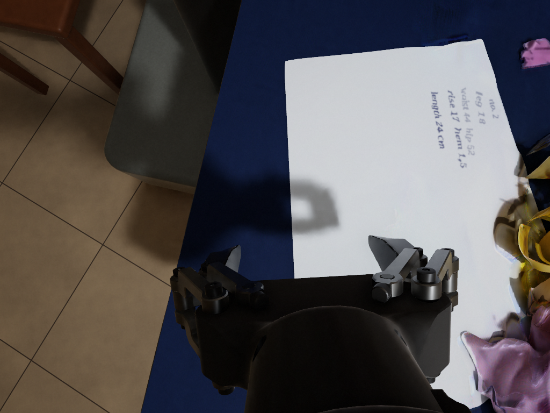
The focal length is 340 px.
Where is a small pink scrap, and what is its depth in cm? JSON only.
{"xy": [539, 49], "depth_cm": 28.4}
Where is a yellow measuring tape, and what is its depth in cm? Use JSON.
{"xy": [525, 229], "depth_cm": 25.4}
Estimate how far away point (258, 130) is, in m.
0.288
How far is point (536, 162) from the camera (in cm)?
27.5
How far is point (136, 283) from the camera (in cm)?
103.6
